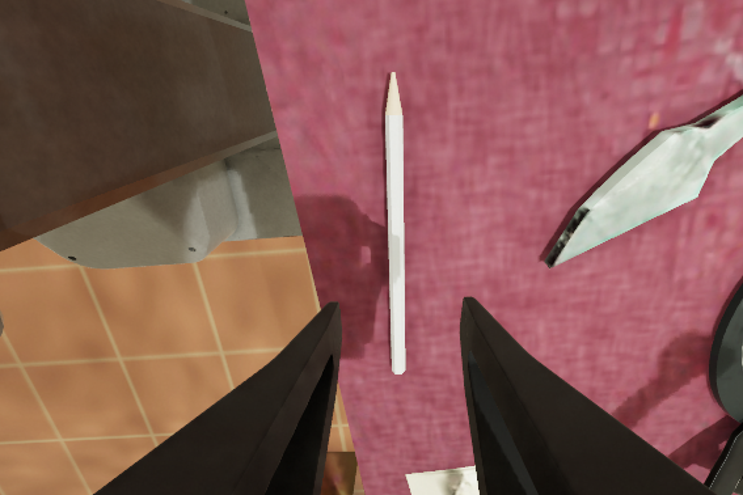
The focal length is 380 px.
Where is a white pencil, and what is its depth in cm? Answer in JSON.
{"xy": [397, 240], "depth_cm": 14.9}
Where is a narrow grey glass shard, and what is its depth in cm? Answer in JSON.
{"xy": [598, 220], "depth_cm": 14.4}
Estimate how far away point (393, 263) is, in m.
0.152
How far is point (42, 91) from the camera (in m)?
0.163
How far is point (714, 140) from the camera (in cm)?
13.3
